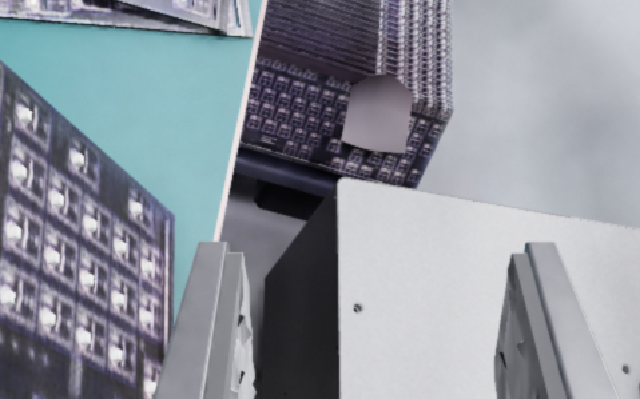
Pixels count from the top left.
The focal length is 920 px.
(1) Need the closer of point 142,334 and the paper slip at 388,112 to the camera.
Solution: Point 142,334.
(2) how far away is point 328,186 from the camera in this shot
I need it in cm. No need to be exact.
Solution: 118 centimeters.
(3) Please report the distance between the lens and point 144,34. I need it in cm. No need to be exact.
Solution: 42 centimeters.
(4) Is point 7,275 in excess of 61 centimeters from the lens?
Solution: No.
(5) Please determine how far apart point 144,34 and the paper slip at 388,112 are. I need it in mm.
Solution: 690 millimeters.
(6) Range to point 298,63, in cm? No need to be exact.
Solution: 106 centimeters.
